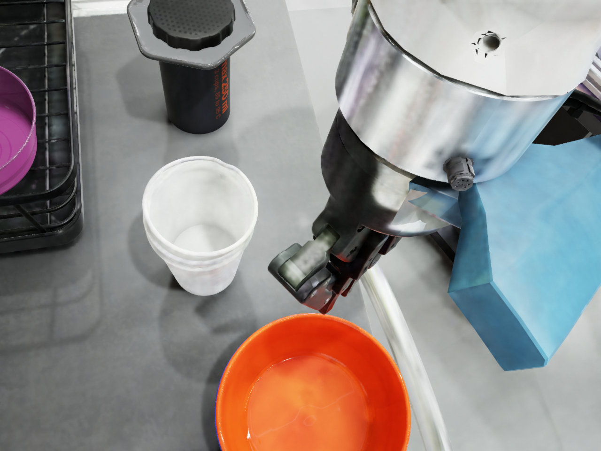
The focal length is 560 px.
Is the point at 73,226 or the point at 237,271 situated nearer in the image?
the point at 73,226

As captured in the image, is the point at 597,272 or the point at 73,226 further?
the point at 73,226

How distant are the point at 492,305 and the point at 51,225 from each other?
0.36 metres

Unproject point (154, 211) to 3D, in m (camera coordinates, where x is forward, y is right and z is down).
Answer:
(0.414, -0.107, -0.011)

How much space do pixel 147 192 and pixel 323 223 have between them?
16.3 cm

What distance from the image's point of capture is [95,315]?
1.522 ft

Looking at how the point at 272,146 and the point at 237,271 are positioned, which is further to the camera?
the point at 272,146

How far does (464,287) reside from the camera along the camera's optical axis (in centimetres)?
20.2

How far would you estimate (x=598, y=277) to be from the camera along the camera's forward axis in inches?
8.58

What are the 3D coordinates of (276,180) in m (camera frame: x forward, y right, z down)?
(0.541, -0.023, -0.043)

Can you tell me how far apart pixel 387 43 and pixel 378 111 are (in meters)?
0.03

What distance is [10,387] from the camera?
432 mm

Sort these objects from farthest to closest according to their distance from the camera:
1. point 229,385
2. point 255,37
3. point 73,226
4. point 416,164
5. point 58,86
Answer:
point 255,37 > point 58,86 > point 73,226 > point 229,385 > point 416,164

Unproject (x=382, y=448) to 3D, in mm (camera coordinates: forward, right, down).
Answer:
(418, 61, 166)

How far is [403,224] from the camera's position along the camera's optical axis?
0.836 ft

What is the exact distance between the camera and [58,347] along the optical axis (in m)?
0.45

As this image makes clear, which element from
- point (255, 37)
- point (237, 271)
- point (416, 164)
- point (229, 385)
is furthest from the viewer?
point (255, 37)

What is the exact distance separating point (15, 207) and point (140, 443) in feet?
0.64

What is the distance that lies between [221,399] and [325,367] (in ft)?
0.32

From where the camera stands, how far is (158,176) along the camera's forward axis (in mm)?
398

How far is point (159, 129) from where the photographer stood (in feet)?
1.81

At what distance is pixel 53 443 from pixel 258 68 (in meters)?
0.40

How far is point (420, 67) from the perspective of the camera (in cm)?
18.5
